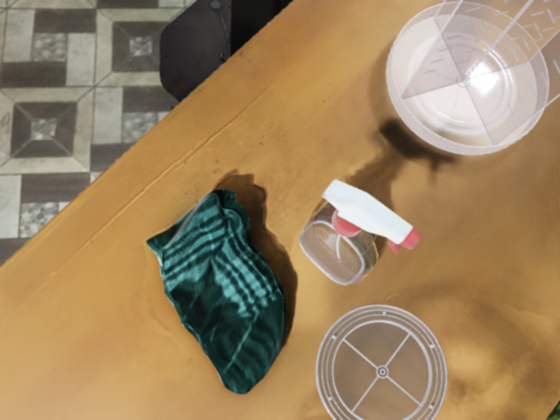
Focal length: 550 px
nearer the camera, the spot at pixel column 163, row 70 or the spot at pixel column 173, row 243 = The spot at pixel column 173, row 243
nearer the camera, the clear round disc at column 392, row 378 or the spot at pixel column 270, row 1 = The clear round disc at column 392, row 378
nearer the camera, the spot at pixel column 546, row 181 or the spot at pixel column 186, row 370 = The spot at pixel column 186, row 370
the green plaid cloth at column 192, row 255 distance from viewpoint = 0.661 m
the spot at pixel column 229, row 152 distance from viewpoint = 0.756 m
